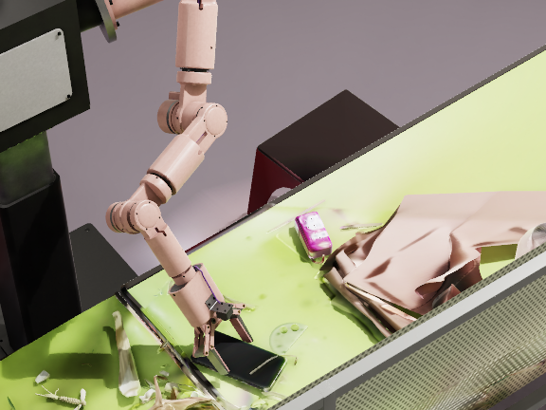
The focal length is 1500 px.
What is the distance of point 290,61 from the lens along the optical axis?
4592mm

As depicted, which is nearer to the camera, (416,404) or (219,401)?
(416,404)

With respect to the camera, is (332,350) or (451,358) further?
(332,350)

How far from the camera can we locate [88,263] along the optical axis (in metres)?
3.607

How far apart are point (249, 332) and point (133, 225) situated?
340mm

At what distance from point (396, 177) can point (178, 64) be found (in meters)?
0.559

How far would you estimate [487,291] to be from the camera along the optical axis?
236.0cm

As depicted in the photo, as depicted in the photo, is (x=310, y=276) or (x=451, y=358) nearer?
(x=451, y=358)

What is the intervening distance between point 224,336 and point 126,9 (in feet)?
2.100

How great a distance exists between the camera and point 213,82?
4533 mm

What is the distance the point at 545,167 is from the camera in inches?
122.18

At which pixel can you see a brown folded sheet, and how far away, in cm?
[334, 277], 286.9 cm

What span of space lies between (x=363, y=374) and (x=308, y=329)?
57.1 cm

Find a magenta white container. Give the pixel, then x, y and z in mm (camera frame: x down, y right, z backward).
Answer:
(312, 227), at (44, 78, -2961)

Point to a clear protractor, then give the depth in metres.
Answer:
[278,343], 2.799 metres

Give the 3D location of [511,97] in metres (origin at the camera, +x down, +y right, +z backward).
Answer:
(-0.234, 0.518, -3.250)

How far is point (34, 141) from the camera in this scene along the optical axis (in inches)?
114.02

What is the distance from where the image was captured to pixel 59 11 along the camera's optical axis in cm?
269.4

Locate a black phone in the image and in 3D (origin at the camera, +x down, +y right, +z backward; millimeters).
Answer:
(233, 352), at (273, -73, -2769)

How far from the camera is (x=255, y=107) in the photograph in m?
4.453

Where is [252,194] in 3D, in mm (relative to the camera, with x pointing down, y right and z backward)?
(-27, -51, -3754)
